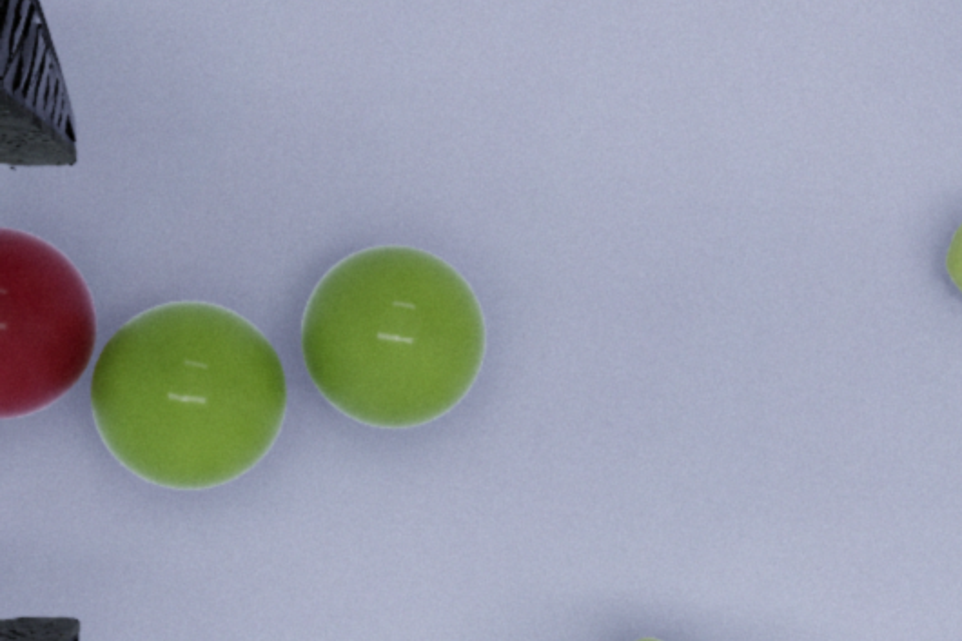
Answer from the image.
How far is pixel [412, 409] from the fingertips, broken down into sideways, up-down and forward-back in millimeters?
Right: 37 mm, down: 3 mm, forward: 60 mm.
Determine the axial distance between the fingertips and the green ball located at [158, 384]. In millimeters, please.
About 41 mm.
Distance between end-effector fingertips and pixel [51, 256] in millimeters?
About 56 mm.
